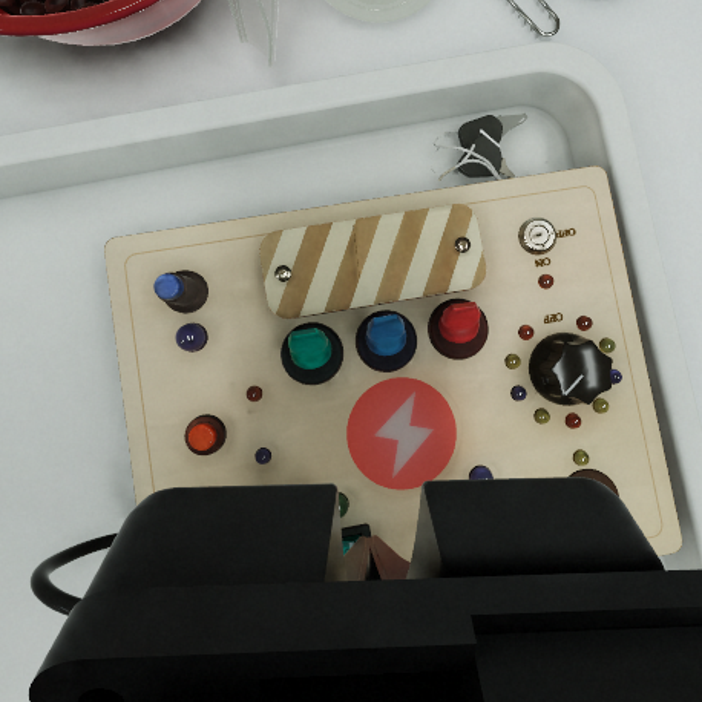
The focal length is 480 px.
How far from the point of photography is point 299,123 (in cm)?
19.0

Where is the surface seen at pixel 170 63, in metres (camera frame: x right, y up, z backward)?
(-0.081, 0.131, -0.211)

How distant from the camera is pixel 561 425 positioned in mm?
180

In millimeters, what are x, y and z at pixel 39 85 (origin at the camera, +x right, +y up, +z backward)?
(-138, 120, -212)

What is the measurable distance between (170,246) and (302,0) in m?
0.134

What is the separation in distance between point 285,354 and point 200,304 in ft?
0.118

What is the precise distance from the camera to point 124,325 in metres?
0.181

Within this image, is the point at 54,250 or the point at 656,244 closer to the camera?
the point at 656,244

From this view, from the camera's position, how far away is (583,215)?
0.177 meters

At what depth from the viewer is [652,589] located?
0.125ft

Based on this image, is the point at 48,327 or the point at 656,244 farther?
the point at 48,327

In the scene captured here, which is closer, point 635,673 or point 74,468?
point 635,673

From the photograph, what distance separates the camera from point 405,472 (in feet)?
0.593

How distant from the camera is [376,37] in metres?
0.210

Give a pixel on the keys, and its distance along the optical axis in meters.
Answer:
(482, 134), 0.200 meters

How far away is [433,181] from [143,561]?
19.6 cm

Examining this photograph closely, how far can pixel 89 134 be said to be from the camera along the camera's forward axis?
0.601ft
